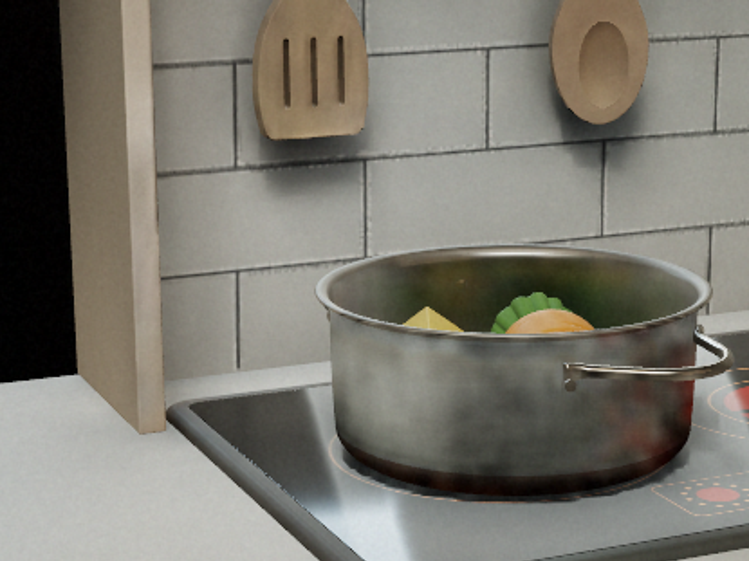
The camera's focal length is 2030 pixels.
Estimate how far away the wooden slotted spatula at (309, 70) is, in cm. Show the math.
Actual size ≈ 4.1 cm
Edge pixels: (252, 70), (367, 70)
Size in the image = 367 − 252 = 115 px
Depth = focal length × actual size ÷ size in the image = 2030 × 4.1 ÷ 115 = 72.4 cm
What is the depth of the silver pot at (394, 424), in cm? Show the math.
Actual size ≈ 11.9 cm
Edge pixels: (332, 369), (728, 369)
Size in the image = 728 − 332 = 396 px
Depth = focal length × actual size ÷ size in the image = 2030 × 11.9 ÷ 396 = 61.0 cm
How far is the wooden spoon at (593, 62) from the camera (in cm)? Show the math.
Actual size ≈ 3.6 cm
Edge pixels: (550, 62), (647, 62)
Size in the image = 647 − 550 = 97 px
Depth = focal length × actual size ÷ size in the image = 2030 × 3.6 ÷ 97 = 75.3 cm
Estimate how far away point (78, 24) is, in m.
0.676
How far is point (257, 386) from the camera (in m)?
0.719
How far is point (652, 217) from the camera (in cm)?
79.3
